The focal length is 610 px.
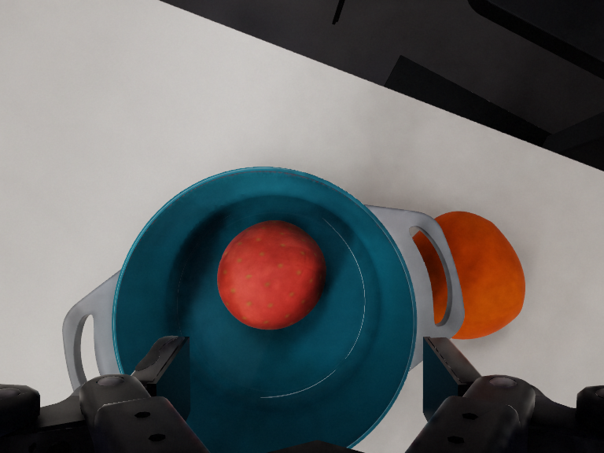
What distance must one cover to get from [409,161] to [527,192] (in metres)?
0.062

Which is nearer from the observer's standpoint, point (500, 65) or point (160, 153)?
point (160, 153)

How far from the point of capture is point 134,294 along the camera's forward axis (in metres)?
0.244

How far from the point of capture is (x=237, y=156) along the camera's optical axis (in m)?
0.308

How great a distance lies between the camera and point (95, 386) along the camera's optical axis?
0.386 feet

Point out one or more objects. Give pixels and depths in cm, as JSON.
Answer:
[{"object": "red round toy fruit", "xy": [285, 260], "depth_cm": 25.5}]

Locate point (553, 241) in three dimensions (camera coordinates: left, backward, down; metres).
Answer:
(-0.127, -0.307, 0.008)

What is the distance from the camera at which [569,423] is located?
4.51 inches

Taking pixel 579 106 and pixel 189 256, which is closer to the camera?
pixel 189 256

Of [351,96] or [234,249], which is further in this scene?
[351,96]

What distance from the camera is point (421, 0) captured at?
109.2 centimetres

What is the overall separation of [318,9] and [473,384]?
105.7 centimetres

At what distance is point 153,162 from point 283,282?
0.336 feet

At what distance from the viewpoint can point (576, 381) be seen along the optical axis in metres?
0.305

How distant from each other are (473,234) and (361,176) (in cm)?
7.0

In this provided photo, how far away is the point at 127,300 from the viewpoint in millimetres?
236

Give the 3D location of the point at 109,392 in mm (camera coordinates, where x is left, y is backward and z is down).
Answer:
(36, -114, 31)

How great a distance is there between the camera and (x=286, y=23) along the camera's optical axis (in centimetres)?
108.9
